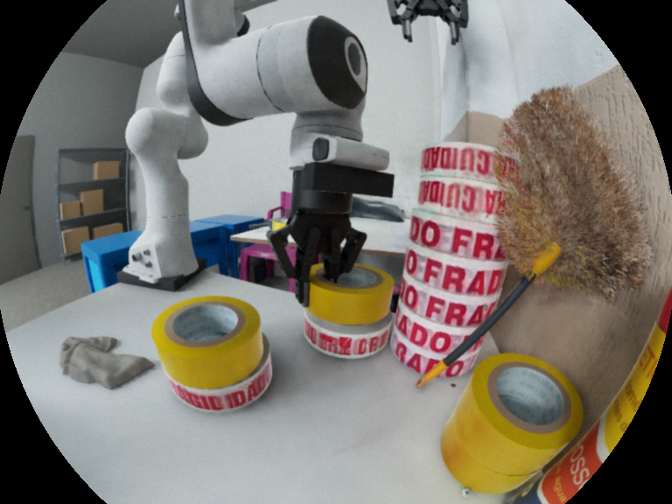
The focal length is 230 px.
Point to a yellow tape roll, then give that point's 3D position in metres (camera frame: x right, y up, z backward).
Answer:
(367, 299), at (0.037, -0.057, -0.274)

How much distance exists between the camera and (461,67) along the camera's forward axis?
1.058 feet

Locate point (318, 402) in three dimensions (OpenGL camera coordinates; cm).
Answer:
(-2.0, -17.1, -22.8)

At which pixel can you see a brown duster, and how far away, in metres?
(587, 188), 0.110 metres

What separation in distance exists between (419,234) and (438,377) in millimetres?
197

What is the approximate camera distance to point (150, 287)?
1.388 ft

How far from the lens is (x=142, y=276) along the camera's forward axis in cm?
41.4

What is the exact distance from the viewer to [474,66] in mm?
295

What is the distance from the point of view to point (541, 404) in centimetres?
13.7

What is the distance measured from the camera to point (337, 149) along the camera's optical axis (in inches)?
7.35

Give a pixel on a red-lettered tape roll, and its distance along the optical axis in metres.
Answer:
[239,390], 0.197 metres

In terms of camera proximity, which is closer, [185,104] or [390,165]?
[185,104]

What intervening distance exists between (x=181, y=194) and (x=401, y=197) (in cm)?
182.0

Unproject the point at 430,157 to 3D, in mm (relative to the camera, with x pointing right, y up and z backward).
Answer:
(112, 112, -246)

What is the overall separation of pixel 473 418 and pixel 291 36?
1.072 ft

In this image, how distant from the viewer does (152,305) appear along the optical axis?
1.189 ft

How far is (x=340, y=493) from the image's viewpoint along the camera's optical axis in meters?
0.12

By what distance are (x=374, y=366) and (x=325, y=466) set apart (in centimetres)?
16.5

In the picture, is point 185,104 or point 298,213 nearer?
point 298,213

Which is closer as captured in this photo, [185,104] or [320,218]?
[320,218]
